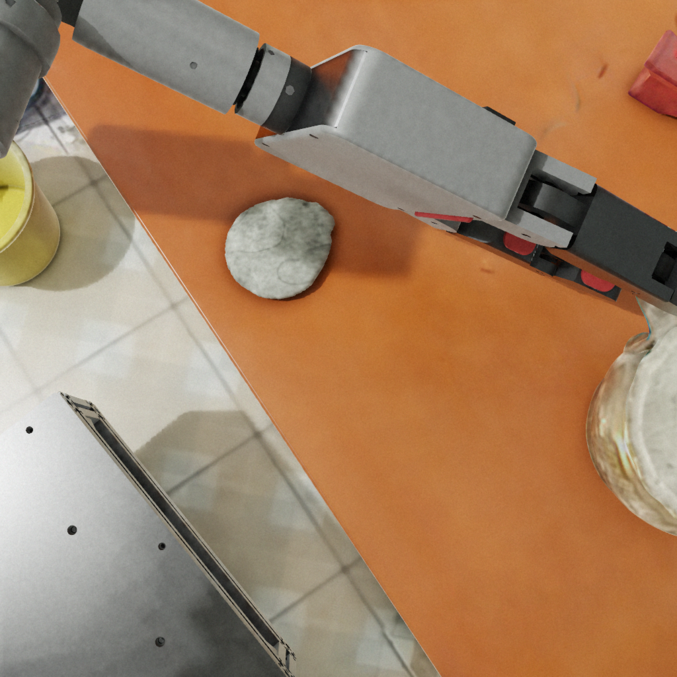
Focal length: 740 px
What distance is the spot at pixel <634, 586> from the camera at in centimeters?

about 61.2 cm

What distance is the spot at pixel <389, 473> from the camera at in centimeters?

about 61.6 cm

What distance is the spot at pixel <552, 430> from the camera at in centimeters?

about 63.1 cm

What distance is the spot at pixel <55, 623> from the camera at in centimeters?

about 96.3 cm

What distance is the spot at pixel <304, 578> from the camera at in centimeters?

about 138.1 cm

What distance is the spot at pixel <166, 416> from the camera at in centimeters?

about 141.7 cm

